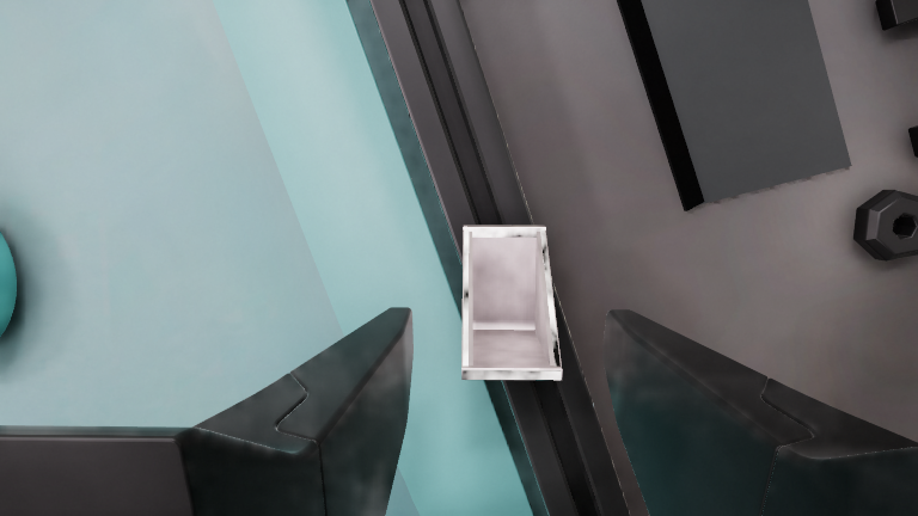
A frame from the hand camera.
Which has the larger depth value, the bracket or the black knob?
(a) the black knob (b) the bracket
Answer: a
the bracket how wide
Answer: 1.8 centimeters
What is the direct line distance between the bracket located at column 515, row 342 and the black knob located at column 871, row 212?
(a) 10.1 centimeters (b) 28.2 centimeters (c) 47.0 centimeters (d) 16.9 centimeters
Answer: a
